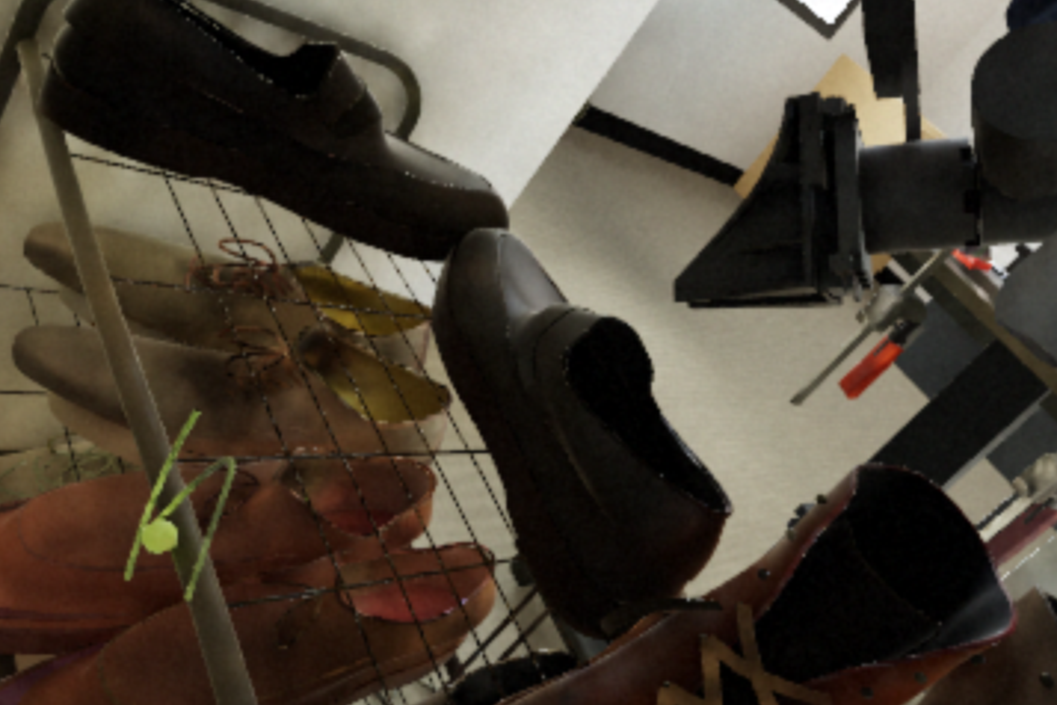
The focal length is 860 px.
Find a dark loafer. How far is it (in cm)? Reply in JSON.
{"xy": [620, 472], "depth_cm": 44.1}
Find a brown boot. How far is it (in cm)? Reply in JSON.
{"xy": [871, 635], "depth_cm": 34.9}
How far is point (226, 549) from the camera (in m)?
0.520
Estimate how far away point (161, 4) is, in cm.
48.6
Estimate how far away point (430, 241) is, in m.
0.618
